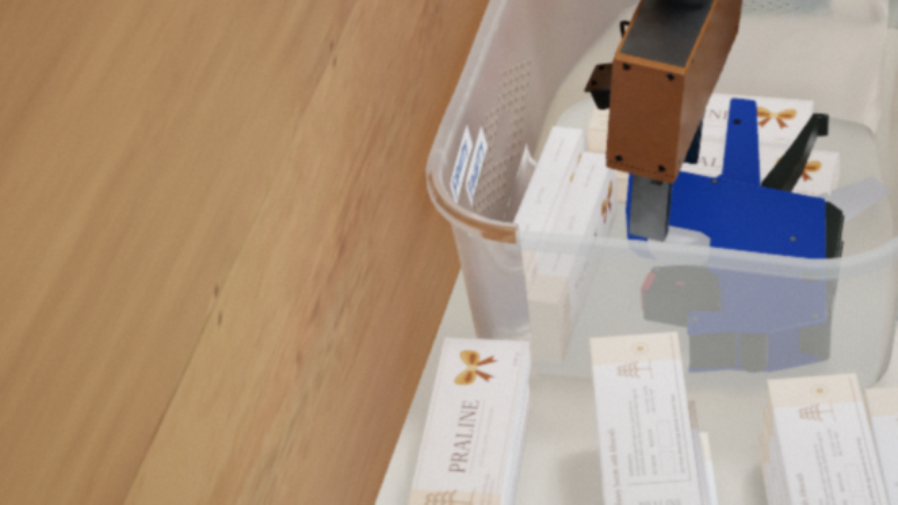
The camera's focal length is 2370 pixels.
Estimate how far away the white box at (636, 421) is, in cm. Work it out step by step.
Real size: about 5.2 cm
Edges: (597, 425), (689, 416)
Size in pixels = sqrt((689 - 597)^2 + (425 - 416)^2) = 92 px
Distance from the camera = focal length * real size / size in pixels = 2370 * 5.2 / 92 = 134.0 cm
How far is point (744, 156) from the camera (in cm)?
157.6
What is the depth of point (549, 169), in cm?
157.7
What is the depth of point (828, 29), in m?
1.644
